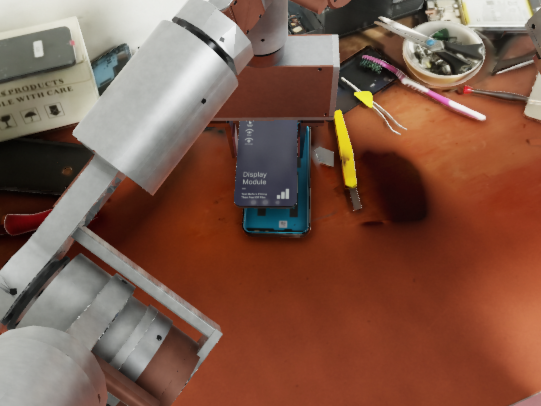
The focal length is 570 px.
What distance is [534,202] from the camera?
69.9 centimetres

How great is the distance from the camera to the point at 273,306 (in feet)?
2.106

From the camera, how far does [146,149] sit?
1.255ft

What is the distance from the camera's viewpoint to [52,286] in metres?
0.368

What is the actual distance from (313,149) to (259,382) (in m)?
0.307

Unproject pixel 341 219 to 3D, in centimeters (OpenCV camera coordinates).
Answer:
(8.6, 2.0, 69.7)

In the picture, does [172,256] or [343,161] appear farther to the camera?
[343,161]

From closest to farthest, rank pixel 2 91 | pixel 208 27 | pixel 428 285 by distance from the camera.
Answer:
1. pixel 208 27
2. pixel 428 285
3. pixel 2 91

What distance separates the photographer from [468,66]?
0.797m

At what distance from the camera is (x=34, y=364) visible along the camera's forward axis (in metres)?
0.242

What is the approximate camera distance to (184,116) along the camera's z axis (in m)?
0.391

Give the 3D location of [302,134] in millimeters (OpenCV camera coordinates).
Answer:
(37, -79, 666)

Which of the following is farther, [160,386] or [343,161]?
[343,161]

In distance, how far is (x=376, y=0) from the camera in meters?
0.828

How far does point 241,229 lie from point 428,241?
22.1 cm

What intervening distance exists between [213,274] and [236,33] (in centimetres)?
33.6

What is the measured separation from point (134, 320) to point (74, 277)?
0.163 feet
